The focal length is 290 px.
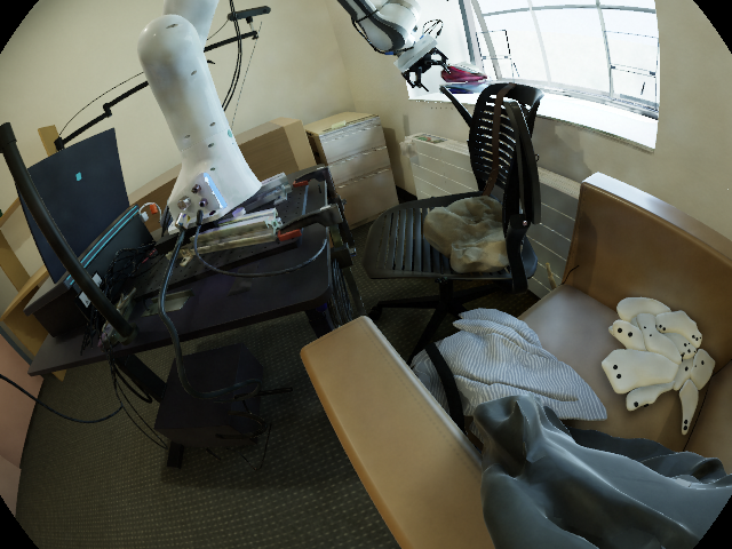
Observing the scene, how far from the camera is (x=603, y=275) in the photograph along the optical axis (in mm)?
556

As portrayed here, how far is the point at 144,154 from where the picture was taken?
5.100 feet

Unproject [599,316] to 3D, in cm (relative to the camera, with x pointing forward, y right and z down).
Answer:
(54.2, 55.7, 9.9)

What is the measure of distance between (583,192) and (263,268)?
0.68m

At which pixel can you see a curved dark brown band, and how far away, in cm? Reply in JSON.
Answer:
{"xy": [495, 159], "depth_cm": 77.8}

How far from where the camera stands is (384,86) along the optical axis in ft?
4.93

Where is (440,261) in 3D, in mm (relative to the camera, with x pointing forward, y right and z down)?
(792, 206, -36)

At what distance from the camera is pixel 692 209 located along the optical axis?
0.39m

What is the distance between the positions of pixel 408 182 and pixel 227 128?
1.55m

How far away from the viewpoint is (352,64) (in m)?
1.69

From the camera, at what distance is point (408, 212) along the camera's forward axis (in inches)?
39.87

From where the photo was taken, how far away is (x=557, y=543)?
2.39 inches

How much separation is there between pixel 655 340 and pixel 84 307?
1.17 metres

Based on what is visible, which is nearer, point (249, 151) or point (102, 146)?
point (102, 146)

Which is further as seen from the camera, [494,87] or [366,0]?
[494,87]

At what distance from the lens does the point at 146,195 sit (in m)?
1.12

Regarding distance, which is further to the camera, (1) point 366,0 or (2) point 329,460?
(2) point 329,460

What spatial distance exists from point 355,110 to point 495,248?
187.8cm

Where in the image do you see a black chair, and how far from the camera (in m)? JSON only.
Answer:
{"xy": [525, 178], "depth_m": 0.449}
